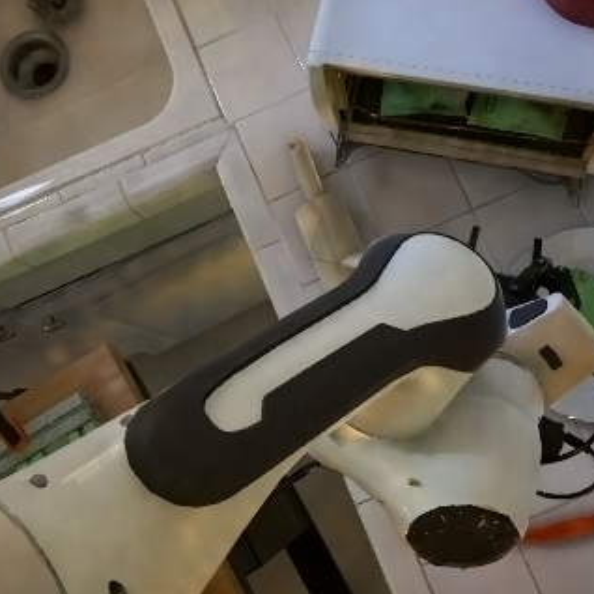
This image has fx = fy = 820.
viewer distance to pixel x=62, y=187 (millimeters) ... 1031
direct distance pixel x=202, y=223–the wooden rolling pin at x=307, y=219 (millimeters) ... 338
measured distance pixel x=200, y=544 to pixel x=275, y=548 (millimeters) ... 1054
further back: pixel x=202, y=223 or the wooden rolling pin at x=307, y=219 ... pixel x=202, y=223
pixel x=200, y=544 observed depth (millimeters) ... 374
